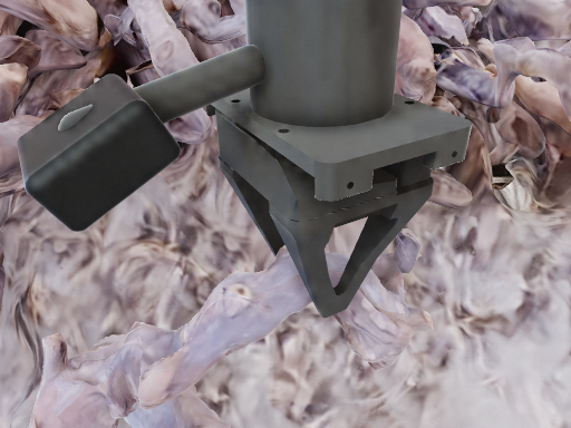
The point at (x=71, y=302) lies at roughly 0.413 m from the camera.
Going straight from the point at (x=543, y=22) to the point at (x=510, y=376) covers 0.358 m.
The picture puts the point at (x=203, y=181) at a depth of 0.451 m.
For the point at (x=337, y=326) versus the point at (x=376, y=128), closer to the camera is the point at (x=376, y=128).
Of the point at (x=543, y=22) and the point at (x=90, y=21), the more remote from the camera is the point at (x=543, y=22).
The z-distance from the camera to the point at (x=510, y=376) is 0.375 m.
